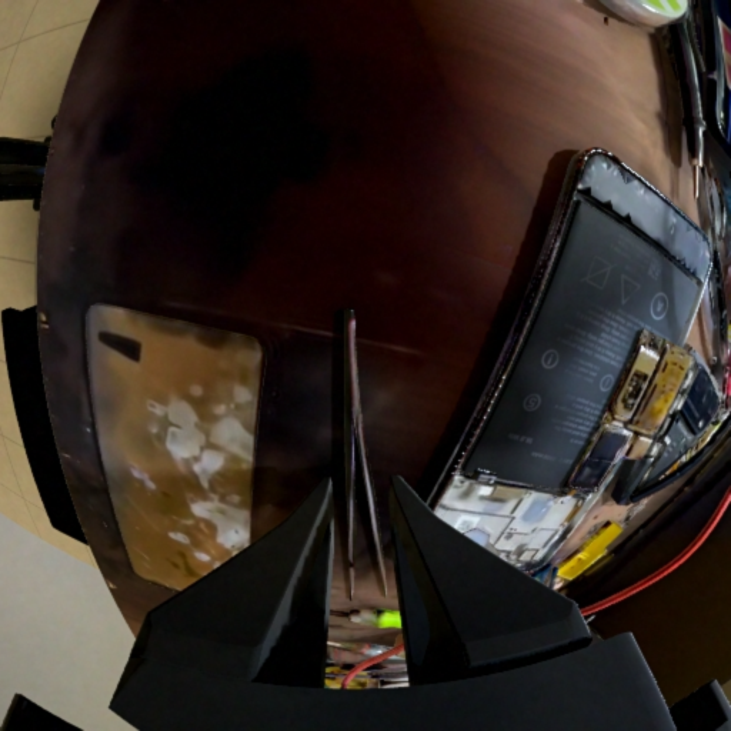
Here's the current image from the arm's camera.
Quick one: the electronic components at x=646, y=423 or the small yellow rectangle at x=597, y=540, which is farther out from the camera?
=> the small yellow rectangle
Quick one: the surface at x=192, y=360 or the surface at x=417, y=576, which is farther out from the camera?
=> the surface at x=192, y=360
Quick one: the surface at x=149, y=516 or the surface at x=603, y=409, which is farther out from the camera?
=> the surface at x=149, y=516
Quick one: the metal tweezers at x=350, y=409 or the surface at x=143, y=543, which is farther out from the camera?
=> the surface at x=143, y=543
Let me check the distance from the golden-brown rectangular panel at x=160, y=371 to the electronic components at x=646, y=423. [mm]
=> 184 millimetres
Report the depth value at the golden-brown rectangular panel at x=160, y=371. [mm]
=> 110 millimetres
